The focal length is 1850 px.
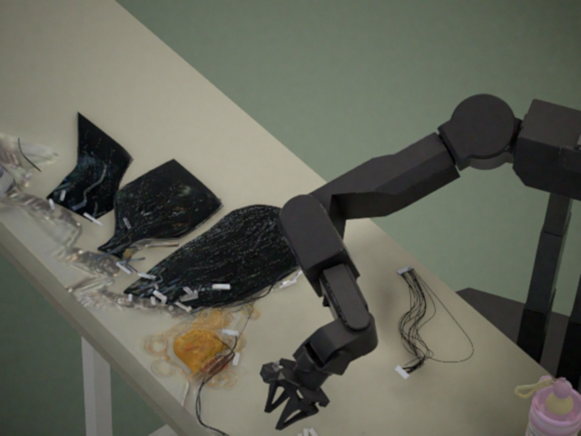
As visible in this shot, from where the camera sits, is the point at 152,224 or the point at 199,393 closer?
the point at 199,393

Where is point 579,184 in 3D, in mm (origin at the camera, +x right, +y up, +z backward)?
(520, 60, -3333)

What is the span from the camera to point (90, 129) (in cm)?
385.1

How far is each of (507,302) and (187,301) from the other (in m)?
1.009

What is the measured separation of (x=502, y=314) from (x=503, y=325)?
33mm

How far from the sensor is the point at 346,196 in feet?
11.112

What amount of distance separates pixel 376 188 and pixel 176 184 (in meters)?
0.534

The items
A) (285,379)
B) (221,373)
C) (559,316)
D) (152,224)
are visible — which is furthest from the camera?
(559,316)

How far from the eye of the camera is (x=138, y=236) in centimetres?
363.4

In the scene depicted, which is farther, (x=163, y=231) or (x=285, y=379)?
(x=163, y=231)

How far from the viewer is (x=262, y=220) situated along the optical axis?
12.011 feet

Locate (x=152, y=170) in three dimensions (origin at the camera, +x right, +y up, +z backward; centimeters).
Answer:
(-27.9, 9.7, -375.7)

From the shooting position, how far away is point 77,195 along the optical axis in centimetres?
371.7

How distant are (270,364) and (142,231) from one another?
21.91 inches

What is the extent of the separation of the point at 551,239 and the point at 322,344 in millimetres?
640

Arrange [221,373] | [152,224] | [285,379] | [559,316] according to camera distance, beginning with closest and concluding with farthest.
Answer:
[285,379]
[221,373]
[152,224]
[559,316]

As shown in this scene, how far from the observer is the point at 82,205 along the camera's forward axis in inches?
145.00

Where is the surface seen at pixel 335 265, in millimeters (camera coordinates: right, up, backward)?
(80, -85, -3305)

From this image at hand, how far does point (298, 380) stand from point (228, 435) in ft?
0.601

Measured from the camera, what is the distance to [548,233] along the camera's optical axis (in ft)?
11.867

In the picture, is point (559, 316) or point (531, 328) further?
point (559, 316)

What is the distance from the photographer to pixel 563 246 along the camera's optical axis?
3693 millimetres

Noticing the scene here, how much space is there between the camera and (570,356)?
3.826 meters
